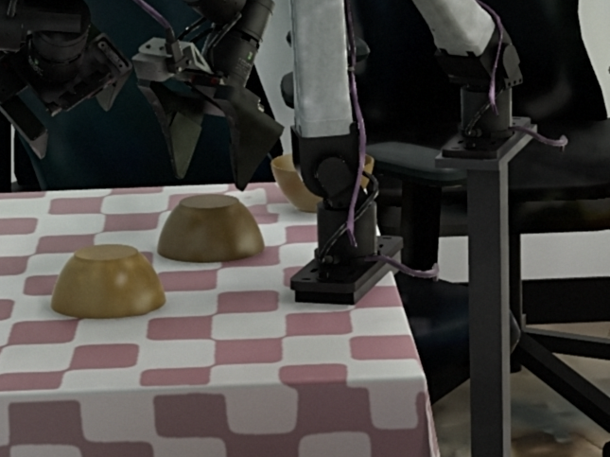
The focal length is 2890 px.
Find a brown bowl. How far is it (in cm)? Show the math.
Location: (207, 226)
Edges: (161, 228), (259, 228)
Apparent span = 259 - 161 = 98 px
True span ≈ 10.7 cm
Distance from the camera = focal length · true span / apparent span = 2890 · 10.7 / 98 = 315.5 cm
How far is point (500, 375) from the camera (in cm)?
363.9
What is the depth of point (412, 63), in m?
5.00
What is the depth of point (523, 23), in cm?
502.6
